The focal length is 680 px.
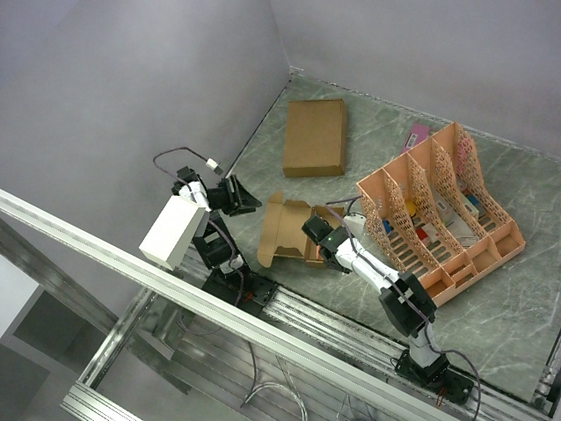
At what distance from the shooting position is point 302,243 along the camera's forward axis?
200.8 cm

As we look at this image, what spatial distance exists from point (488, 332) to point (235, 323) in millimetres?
1081

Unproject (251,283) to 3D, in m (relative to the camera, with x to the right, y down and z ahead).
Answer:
(-0.087, 0.215, 1.989)

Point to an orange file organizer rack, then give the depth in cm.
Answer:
(404, 167), 188.5 cm

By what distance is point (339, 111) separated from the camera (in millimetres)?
2204

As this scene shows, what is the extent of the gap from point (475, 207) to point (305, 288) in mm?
544

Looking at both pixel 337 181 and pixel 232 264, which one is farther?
pixel 337 181

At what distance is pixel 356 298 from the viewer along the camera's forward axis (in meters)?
1.948

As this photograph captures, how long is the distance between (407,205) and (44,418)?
5.799 feet

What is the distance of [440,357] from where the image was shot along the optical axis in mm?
1653

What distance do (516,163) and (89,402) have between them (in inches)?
57.09

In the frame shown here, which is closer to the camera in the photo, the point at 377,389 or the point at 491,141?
the point at 377,389

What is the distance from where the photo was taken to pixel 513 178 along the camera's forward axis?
2.032 metres

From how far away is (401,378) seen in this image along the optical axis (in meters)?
1.814

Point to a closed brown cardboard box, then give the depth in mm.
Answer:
(309, 135), 2178 mm

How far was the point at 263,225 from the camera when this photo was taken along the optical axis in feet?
6.716

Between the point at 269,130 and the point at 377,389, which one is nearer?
the point at 377,389

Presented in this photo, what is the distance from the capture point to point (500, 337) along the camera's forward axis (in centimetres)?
181.5

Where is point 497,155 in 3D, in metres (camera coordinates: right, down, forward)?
(0.667, -0.171, 2.081)
